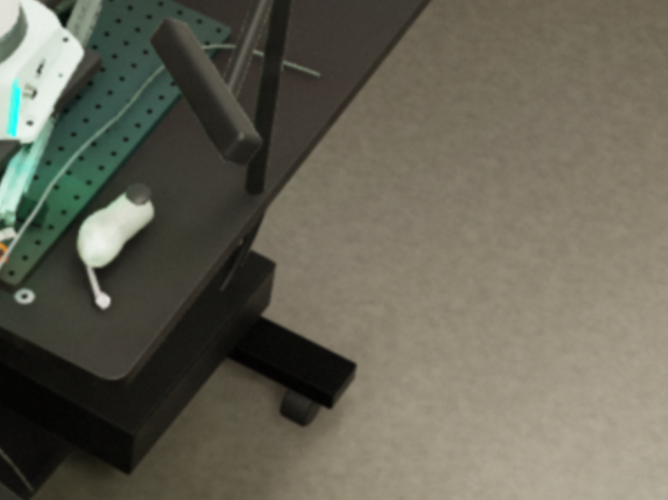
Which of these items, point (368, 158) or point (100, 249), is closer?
point (100, 249)

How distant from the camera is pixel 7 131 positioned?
9.609 ft

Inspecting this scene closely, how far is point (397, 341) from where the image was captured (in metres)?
3.949

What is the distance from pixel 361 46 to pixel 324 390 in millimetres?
731

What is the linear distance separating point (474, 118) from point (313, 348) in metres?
0.621

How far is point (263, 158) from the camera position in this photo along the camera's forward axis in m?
2.952

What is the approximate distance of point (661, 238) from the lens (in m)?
4.143

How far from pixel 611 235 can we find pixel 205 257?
1323mm

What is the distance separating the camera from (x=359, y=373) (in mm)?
3903

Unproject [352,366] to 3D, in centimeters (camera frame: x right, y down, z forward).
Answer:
(2.5, 15.8, 378.8)

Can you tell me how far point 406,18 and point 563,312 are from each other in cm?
93.4

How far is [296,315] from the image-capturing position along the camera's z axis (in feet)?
12.985

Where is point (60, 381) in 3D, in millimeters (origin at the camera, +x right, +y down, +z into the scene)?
(-354, 171, 3587)

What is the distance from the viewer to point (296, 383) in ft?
12.379

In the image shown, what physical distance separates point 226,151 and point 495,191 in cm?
176.7

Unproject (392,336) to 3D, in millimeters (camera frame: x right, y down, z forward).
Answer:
(83, 123, 3955)

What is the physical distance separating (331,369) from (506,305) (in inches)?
14.09

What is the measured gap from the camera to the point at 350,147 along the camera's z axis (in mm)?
4187

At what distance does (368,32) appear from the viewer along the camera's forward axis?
317.6cm
